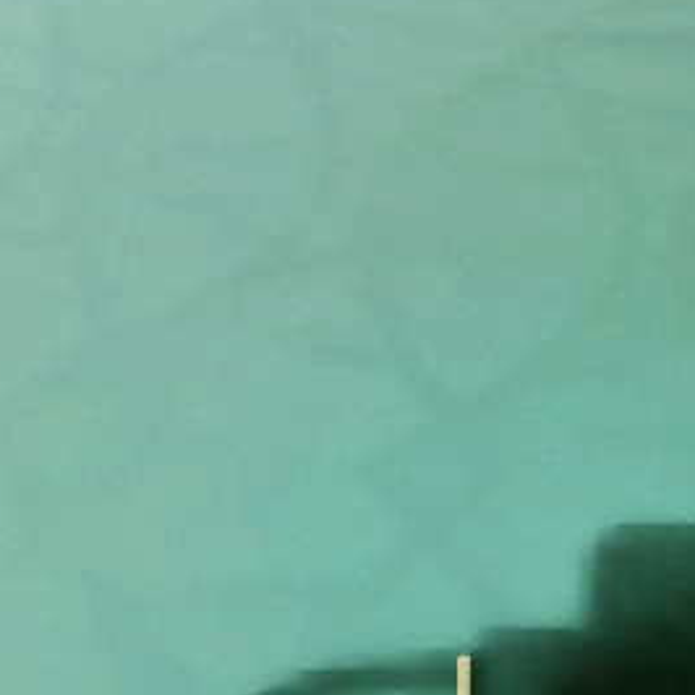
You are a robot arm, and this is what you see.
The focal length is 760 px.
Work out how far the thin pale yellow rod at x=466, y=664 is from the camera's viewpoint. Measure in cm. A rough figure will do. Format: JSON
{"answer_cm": 11}
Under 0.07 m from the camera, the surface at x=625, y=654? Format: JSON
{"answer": false}
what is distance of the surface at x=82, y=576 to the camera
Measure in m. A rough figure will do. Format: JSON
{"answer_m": 0.13}
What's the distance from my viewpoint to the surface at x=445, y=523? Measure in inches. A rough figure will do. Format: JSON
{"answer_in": 5}
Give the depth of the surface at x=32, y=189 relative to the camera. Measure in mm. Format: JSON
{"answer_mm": 181}
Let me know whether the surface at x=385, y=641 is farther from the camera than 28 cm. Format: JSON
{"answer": false}
